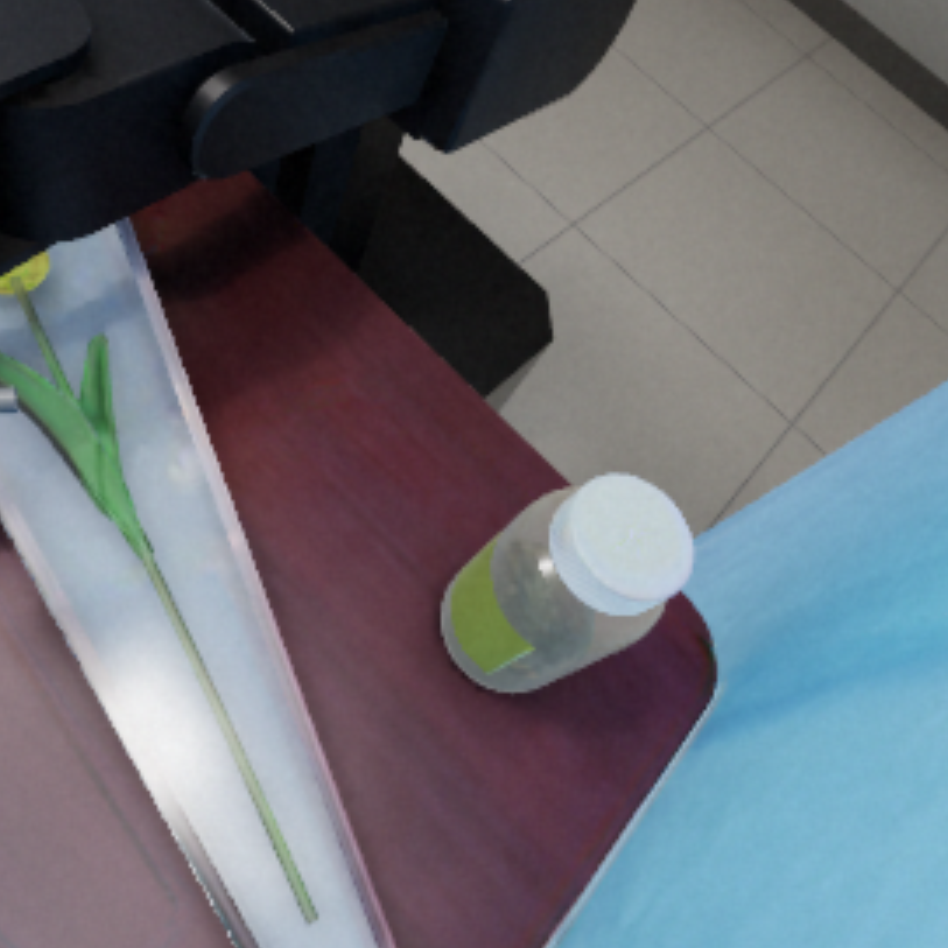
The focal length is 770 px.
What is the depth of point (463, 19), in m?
0.35
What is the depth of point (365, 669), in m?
0.33
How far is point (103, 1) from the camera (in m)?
0.26
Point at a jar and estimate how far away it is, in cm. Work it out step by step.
Pixel: (484, 610)
Endpoints: (492, 542), (586, 664)
Span in the image = √((586 - 492)² + (664 - 542)²) = 154 px
True span ≈ 5.6 cm
Distance = focal length · true span / span in the image = 770 · 5.6 / 154 = 28.0 cm
